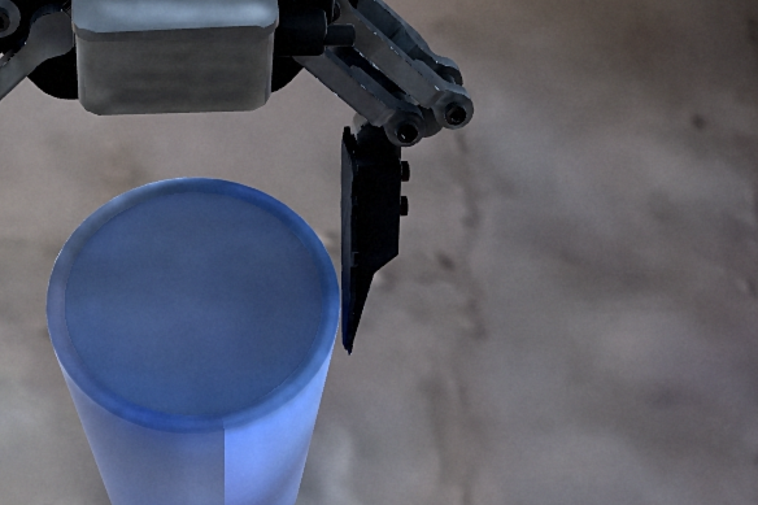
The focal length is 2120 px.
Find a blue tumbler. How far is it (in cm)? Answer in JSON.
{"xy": [209, 286], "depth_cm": 55.3}
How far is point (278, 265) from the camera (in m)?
0.56
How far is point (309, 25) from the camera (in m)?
0.45
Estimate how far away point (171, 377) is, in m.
0.54
